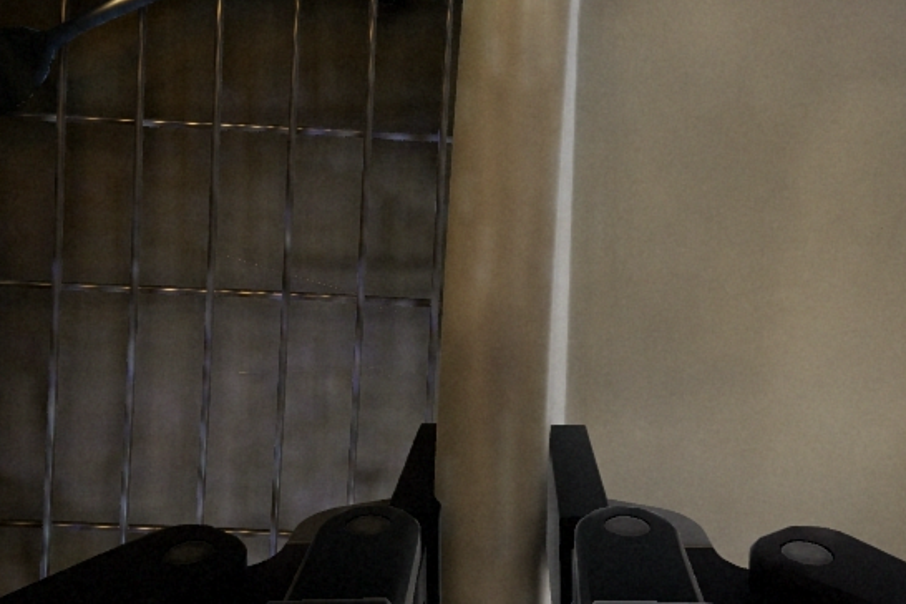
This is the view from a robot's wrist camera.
Operator: Give the straight-line distance between the fork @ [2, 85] and the tool tip. Answer in a sentence.
Robot: The gap from the gripper tips to the fork is around 23.8 centimetres.
